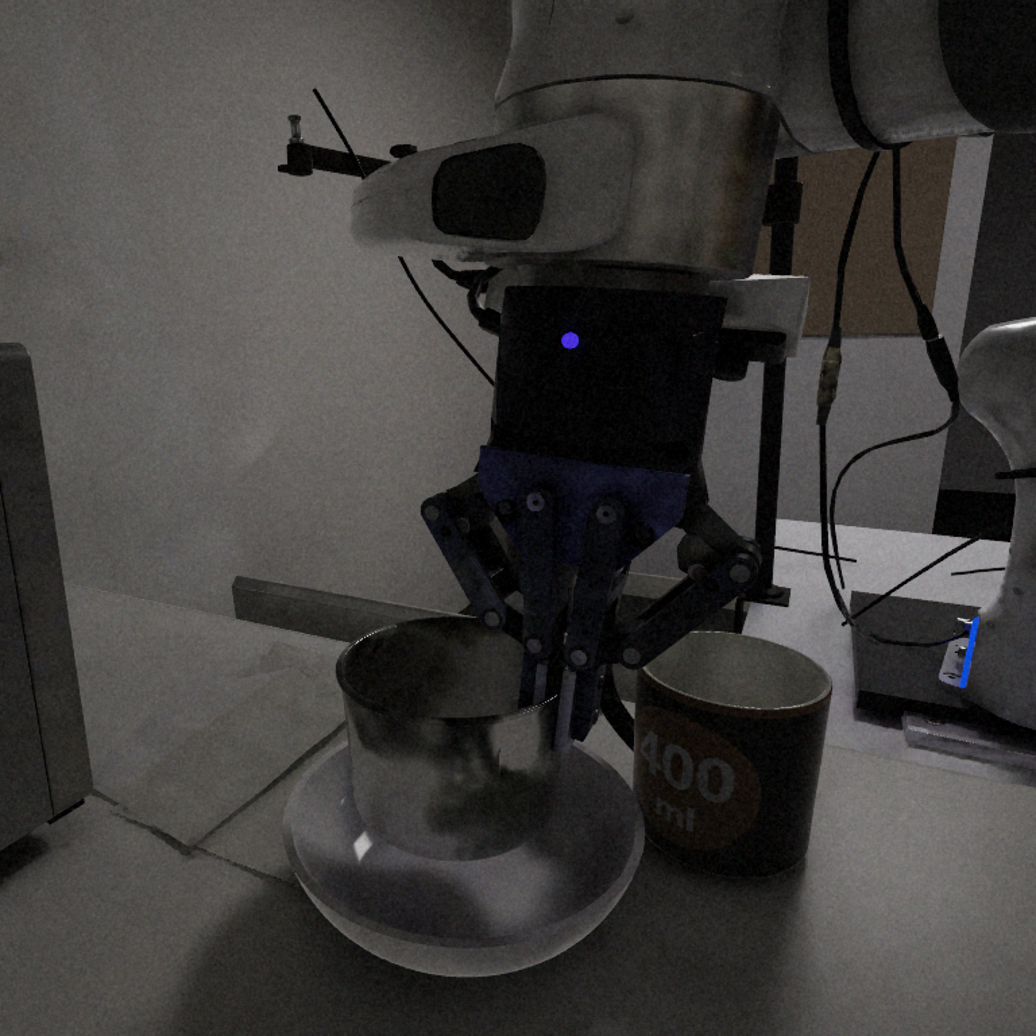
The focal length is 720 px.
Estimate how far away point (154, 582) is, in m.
1.63
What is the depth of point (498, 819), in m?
0.28
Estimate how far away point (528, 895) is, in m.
0.32
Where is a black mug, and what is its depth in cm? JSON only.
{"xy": [742, 768], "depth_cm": 32.6}
